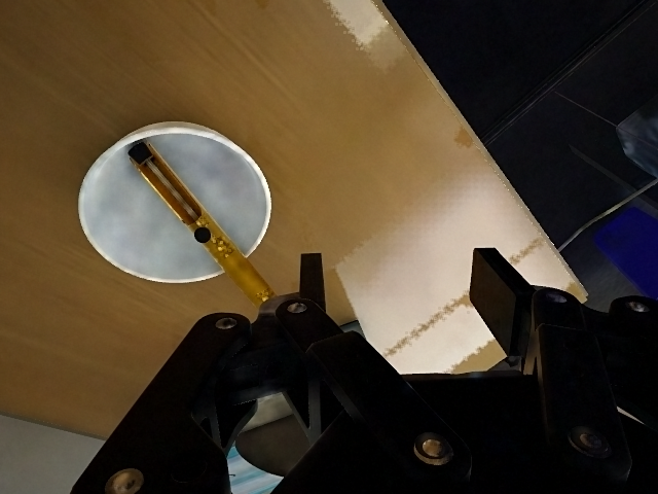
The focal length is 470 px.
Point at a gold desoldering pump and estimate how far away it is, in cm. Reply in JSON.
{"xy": [183, 205], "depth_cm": 34.3}
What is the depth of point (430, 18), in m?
1.17
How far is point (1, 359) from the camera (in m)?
0.45
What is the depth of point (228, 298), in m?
0.48
